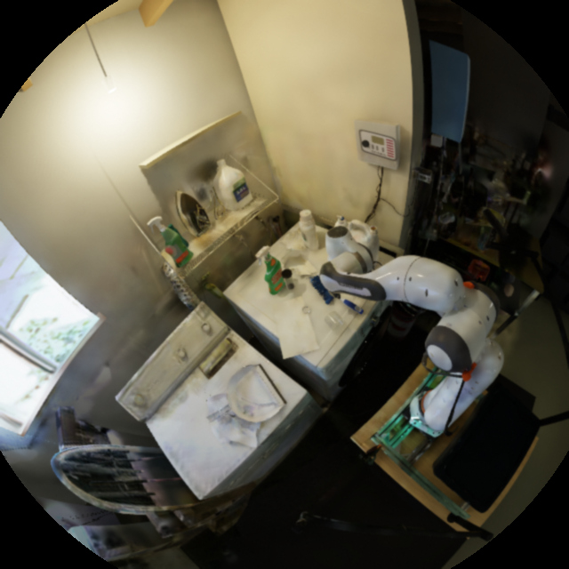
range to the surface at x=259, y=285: 117 centimeters
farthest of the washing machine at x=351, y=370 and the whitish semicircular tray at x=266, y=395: the washing machine
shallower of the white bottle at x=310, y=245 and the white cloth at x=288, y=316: the white cloth
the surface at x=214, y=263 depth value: 144 centimeters
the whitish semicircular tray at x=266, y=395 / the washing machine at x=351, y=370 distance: 45 centimeters
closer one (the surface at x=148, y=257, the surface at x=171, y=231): the surface at x=171, y=231
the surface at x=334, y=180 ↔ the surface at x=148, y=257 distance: 109 centimeters
